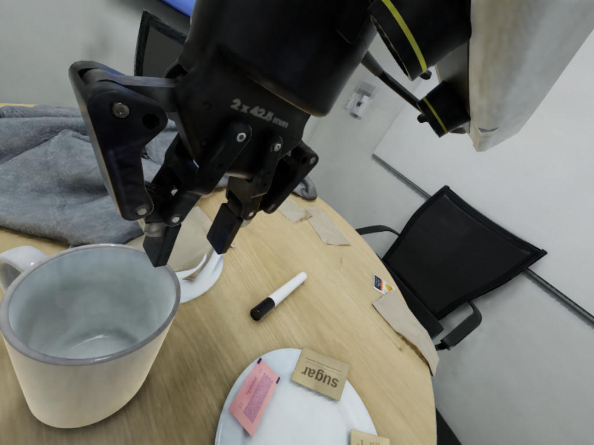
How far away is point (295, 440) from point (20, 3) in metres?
1.969

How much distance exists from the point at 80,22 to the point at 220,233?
1.778 meters

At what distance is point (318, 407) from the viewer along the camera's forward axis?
28.2cm

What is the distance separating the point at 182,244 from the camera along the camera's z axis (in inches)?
14.10

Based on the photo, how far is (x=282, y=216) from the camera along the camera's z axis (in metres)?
0.599

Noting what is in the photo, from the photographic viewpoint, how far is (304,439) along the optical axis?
24.9 cm

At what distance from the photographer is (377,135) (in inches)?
63.35

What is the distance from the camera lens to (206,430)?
0.220 meters

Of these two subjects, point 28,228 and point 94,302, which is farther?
point 28,228

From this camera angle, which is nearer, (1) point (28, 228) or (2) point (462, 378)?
(1) point (28, 228)

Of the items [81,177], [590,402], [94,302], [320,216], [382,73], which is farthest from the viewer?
[590,402]

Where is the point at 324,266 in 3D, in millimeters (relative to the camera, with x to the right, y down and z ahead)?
(60, 96, 517)

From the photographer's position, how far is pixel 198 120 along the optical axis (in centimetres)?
10.2

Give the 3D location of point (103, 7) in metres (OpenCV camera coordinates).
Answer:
(-0.978, -1.087, 1.204)

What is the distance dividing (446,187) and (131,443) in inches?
51.73

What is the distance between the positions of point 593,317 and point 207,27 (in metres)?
1.326

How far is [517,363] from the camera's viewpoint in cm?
95.8
